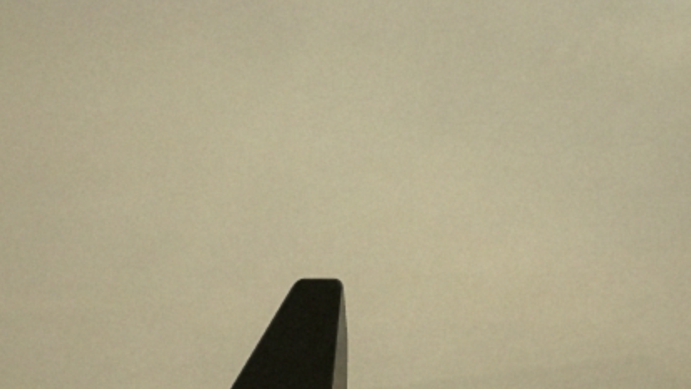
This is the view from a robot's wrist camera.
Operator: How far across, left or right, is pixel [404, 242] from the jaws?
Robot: 1.6cm to the left
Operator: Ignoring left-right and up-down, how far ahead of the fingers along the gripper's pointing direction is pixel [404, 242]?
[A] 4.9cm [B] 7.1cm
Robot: A
